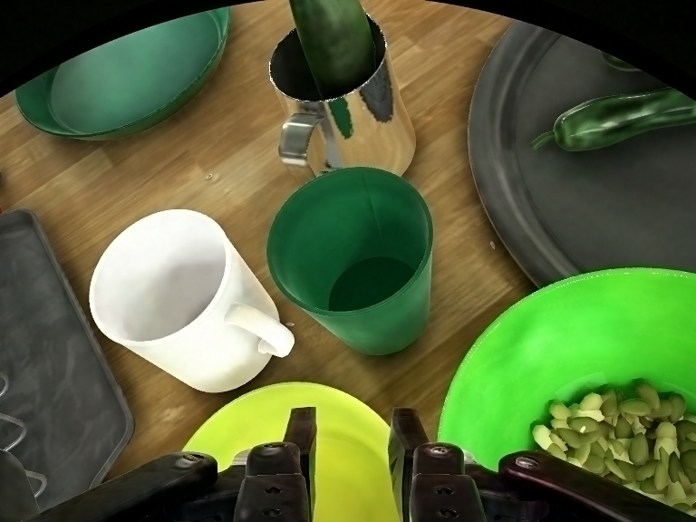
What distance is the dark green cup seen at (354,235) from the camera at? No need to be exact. 32 cm
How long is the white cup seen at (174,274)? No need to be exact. 10 cm
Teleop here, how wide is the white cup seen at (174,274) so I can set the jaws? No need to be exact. 7 cm
